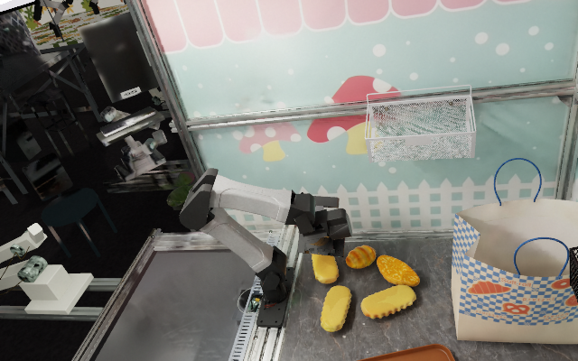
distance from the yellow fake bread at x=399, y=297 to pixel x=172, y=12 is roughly 925 millimeters
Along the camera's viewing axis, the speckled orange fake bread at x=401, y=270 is 1185 millimeters out.
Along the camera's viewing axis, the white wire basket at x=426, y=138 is 1035 millimeters out.
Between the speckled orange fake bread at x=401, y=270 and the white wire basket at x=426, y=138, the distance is 365 millimeters.
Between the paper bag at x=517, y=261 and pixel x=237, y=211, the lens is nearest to the paper bag at x=517, y=261.
